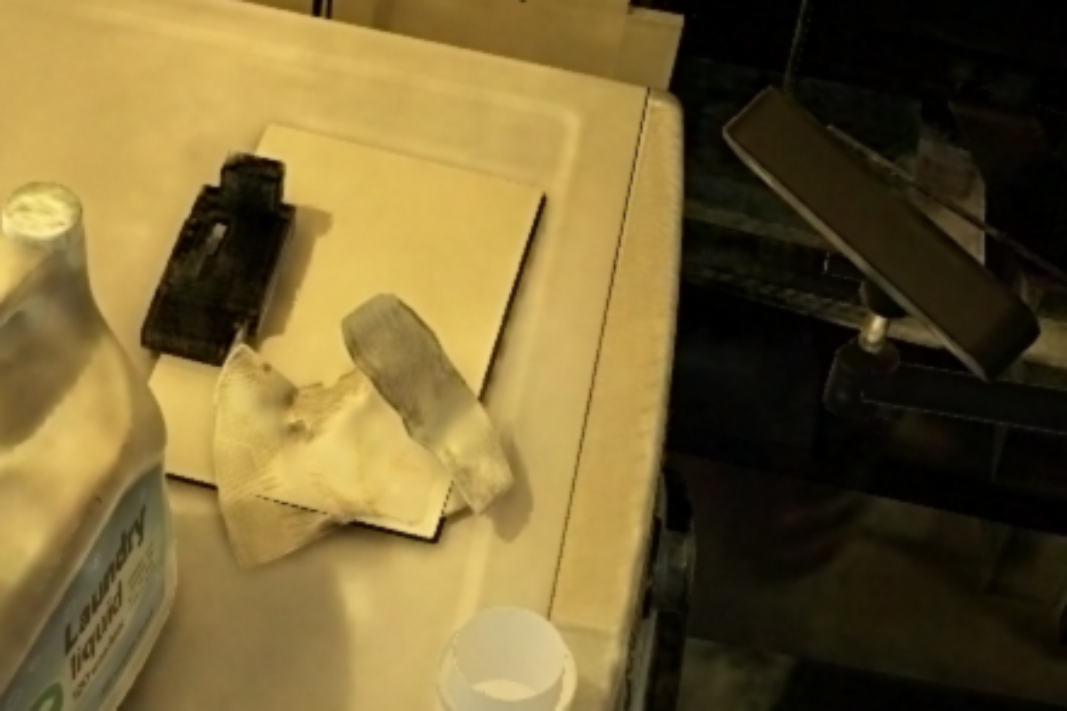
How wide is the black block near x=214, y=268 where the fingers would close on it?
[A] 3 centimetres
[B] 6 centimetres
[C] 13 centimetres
B
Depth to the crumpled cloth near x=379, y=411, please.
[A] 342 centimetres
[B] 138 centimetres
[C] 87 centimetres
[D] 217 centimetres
B
